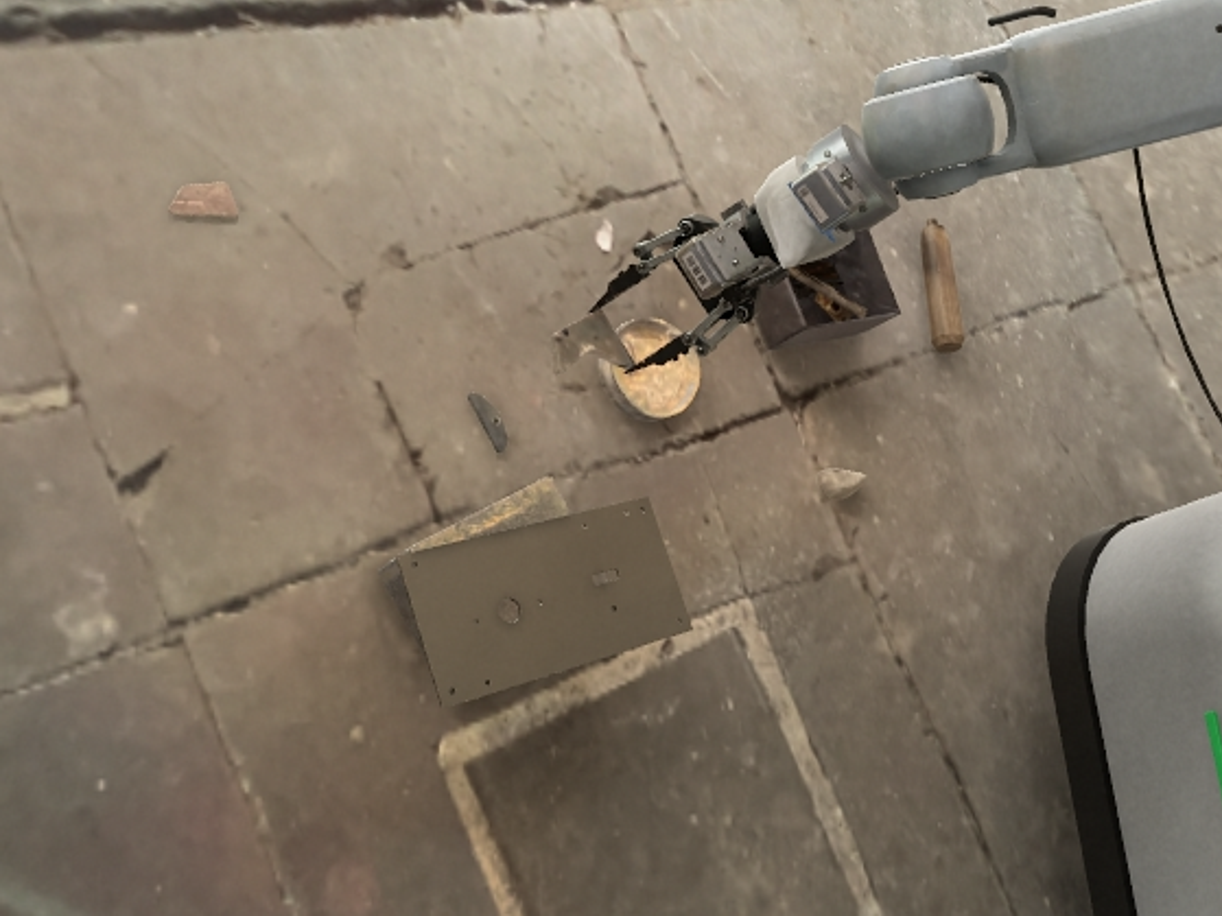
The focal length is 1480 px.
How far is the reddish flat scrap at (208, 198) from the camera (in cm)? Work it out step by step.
Physical span ~ 4.4 cm
Edge pixels: (173, 198), (233, 198)
Span in pixels = 233 - 173 = 60 px
Depth = focal length * physical span / span in pixels = 1480 * 4.4 / 60 = 108.5 cm
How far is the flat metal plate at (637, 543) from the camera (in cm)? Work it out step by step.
Physical span ~ 10.9 cm
Edge pixels: (523, 524), (567, 668)
Span in pixels = sqrt((567 - 523)**2 + (668 - 524)**2) = 151 px
Depth = focal length * physical span / span in pixels = 1480 * 10.9 / 151 = 106.8 cm
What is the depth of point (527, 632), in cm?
105.8
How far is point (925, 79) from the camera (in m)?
1.028
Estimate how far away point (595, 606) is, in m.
1.098
